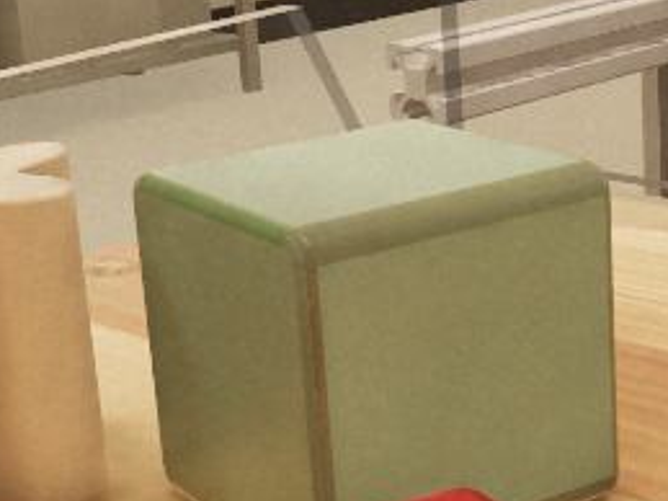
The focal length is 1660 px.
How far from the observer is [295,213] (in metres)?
0.12

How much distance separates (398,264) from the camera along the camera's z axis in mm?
122

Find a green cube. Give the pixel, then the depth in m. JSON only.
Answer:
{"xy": [370, 370], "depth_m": 0.123}

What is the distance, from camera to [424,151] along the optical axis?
141mm

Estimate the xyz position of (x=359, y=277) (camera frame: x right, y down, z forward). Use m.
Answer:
(0.002, 0.002, 0.121)

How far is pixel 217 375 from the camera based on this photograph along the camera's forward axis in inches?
5.29

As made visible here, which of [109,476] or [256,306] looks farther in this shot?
[109,476]

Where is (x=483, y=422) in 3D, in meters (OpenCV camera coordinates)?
(0.012, 0.013, 0.130)

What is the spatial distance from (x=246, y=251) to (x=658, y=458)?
0.04m

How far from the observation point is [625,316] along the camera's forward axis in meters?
0.18

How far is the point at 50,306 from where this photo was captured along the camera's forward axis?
5.60 inches

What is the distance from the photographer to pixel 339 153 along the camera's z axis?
142 mm

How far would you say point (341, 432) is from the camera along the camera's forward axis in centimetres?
12.3

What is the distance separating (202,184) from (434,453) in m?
0.03
